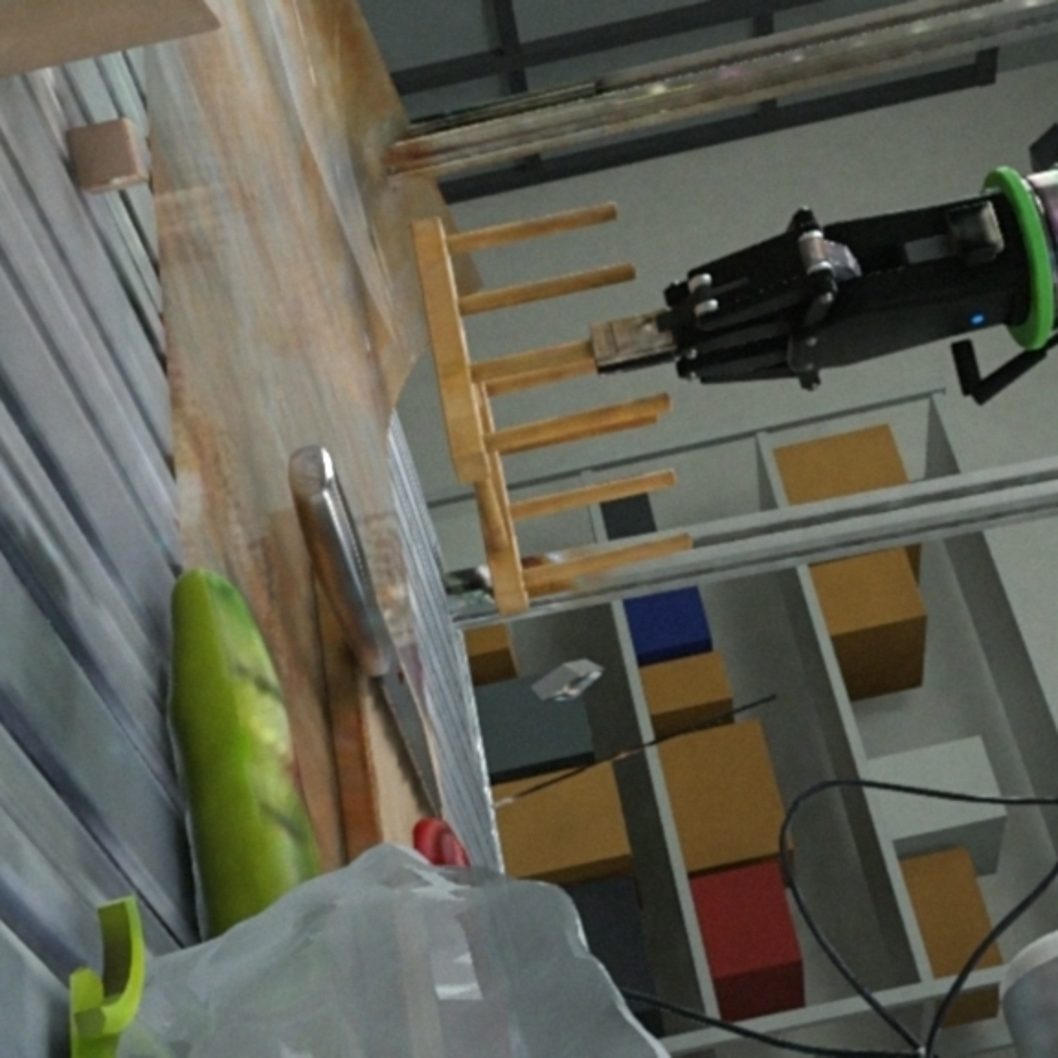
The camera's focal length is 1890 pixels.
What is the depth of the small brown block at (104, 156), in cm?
53.2
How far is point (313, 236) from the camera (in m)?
1.130
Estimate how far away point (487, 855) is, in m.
1.431
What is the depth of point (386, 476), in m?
1.271
